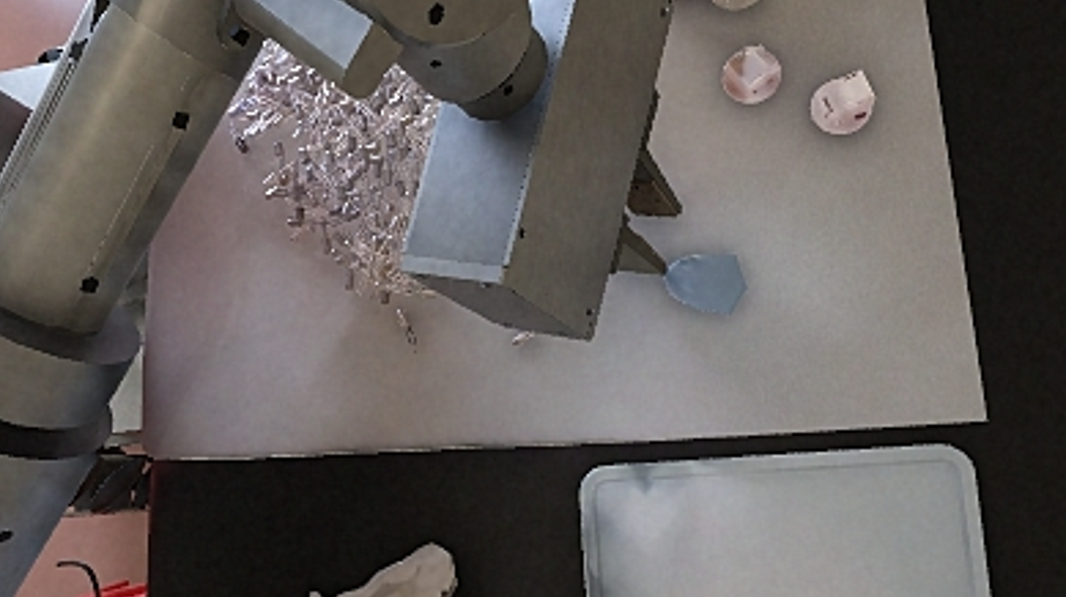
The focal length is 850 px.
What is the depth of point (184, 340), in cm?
50.5
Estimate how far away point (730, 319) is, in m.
0.440
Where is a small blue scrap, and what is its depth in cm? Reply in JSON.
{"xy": [702, 283], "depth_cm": 43.6}
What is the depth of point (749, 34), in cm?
45.4
